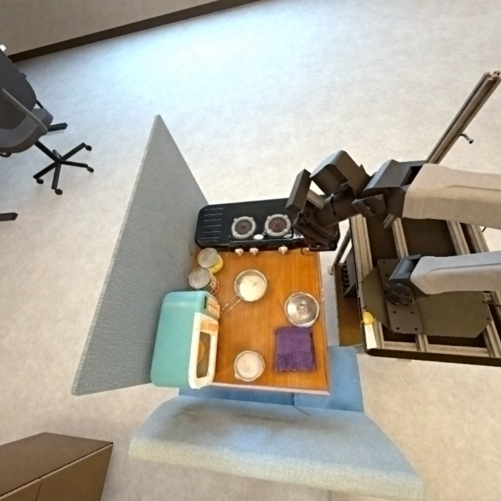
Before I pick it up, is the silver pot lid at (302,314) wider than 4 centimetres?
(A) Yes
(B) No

A

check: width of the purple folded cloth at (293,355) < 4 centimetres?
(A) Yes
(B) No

B

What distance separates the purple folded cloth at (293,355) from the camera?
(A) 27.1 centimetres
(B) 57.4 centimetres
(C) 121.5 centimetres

B

